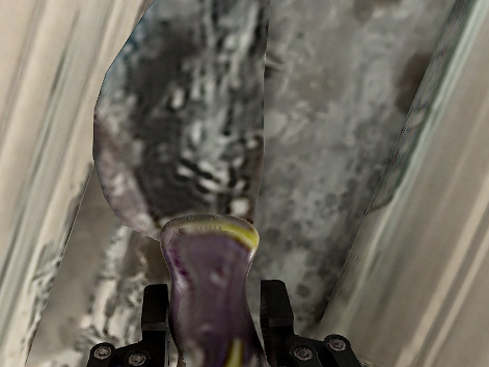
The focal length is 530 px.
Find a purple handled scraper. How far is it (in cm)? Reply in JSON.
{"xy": [181, 88], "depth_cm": 15.8}
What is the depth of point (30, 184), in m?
0.208
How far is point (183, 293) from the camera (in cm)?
16.1
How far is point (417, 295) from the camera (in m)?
0.203
